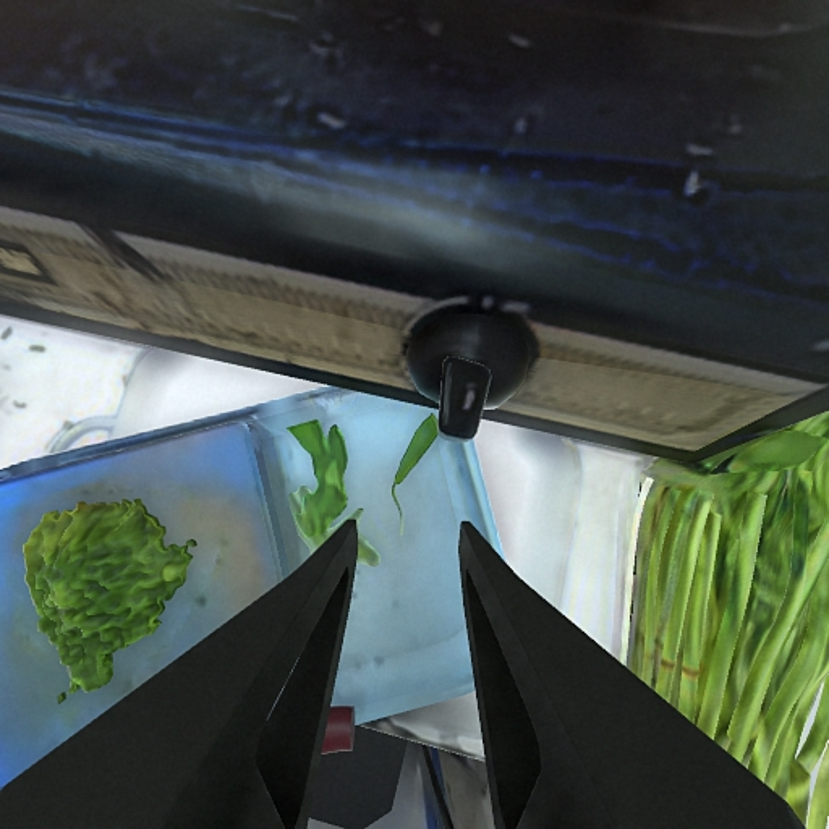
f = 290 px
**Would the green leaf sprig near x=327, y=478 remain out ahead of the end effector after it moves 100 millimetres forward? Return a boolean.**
false

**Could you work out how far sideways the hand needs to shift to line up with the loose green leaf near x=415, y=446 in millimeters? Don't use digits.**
right: two millimetres

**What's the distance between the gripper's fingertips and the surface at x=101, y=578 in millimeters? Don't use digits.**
one hundred sixty-six millimetres

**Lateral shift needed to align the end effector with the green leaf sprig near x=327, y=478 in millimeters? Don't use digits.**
left: fifty-three millimetres

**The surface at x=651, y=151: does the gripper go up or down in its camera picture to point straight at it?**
up

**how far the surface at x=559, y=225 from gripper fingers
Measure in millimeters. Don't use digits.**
one hundred ten millimetres

